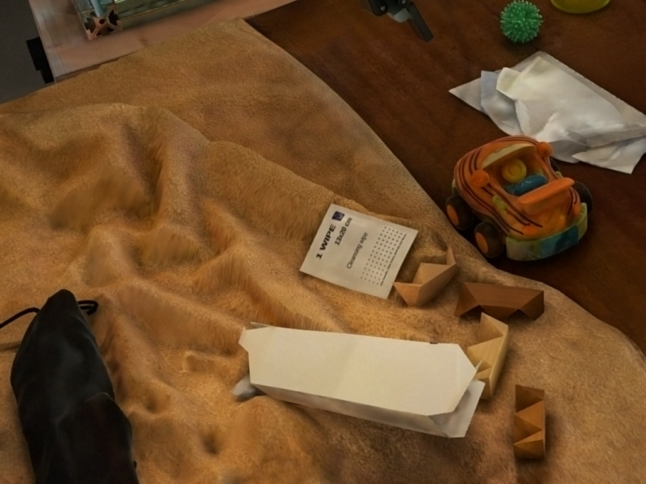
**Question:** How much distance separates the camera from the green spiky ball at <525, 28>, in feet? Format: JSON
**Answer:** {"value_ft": 4.9}

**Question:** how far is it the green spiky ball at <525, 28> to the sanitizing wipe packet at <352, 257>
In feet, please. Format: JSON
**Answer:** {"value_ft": 1.1}

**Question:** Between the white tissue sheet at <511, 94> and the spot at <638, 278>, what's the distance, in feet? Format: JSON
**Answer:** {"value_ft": 0.8}

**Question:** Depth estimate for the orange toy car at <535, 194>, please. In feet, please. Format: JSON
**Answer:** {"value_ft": 4.0}

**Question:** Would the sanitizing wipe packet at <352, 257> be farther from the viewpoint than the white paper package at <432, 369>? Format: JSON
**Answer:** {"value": true}

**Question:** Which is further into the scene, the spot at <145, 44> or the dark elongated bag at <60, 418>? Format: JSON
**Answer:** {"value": "spot at <145, 44>"}

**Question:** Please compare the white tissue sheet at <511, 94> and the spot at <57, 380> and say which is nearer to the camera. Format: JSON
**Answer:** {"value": "spot at <57, 380>"}

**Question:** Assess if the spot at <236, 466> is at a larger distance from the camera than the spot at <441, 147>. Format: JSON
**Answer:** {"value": false}

